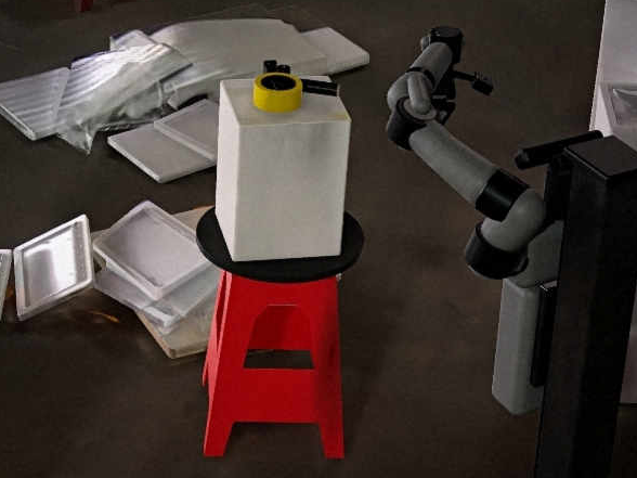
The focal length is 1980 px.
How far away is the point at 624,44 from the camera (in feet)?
16.666

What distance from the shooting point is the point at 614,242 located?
344.5cm

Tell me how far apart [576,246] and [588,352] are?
20.2cm

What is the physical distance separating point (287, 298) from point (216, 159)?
148.9cm

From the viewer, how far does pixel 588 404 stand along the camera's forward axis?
11.863 ft

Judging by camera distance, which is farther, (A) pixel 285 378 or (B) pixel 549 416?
(A) pixel 285 378

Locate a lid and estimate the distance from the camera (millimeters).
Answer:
[160,262], 5160 millimeters

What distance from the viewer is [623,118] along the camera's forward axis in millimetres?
4888

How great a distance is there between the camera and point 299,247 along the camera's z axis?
440.8 centimetres

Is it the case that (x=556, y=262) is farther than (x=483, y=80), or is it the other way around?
(x=483, y=80)

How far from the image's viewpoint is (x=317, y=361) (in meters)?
4.540

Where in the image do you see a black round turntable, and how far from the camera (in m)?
[351,240], 4.503 m

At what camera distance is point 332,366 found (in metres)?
4.549

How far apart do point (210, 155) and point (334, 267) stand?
1.572 m

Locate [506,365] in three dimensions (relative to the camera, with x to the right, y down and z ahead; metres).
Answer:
(0.354, 0.239, 3.722)

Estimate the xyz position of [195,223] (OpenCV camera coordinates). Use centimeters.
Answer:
(-34.0, -4.2, 545.5)

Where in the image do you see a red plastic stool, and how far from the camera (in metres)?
(259, 317), 4.801 metres

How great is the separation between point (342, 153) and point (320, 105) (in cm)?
11.9

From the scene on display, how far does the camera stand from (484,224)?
351.3 centimetres

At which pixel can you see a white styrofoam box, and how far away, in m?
[273,183], 4.310 m

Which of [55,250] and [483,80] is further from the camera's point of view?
[55,250]
